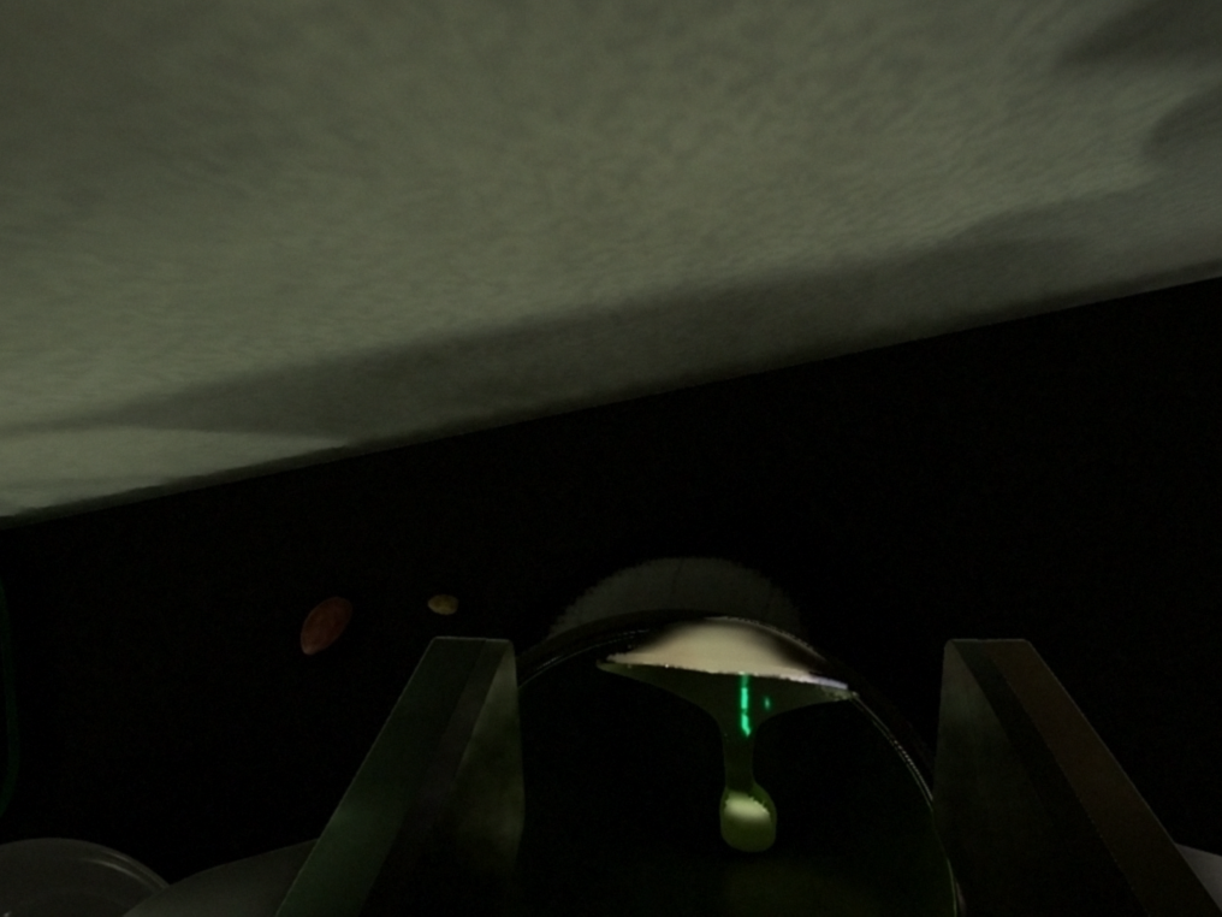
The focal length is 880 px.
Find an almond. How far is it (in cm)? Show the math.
Position in the image: (337, 608)
Edges: (301, 647), (348, 600)
Size in the image = √((348 − 301)² + (647 − 600)²) = 66 px
Actual size ≈ 1.8 cm
Depth = focal length × actual size ÷ size in the image = 880 × 1.8 ÷ 66 = 24.0 cm
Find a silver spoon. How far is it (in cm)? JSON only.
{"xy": [695, 660], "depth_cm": 8.8}
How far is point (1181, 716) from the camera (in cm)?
22.6
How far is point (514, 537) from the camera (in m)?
0.25
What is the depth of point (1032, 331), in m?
0.24
